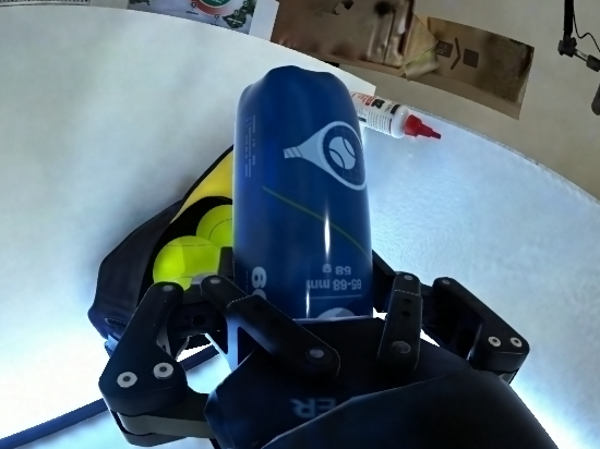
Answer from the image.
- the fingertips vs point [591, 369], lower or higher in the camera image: higher
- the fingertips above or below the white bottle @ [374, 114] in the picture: below
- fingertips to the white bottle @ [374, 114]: 127 mm right, 96 mm up and 187 mm forward
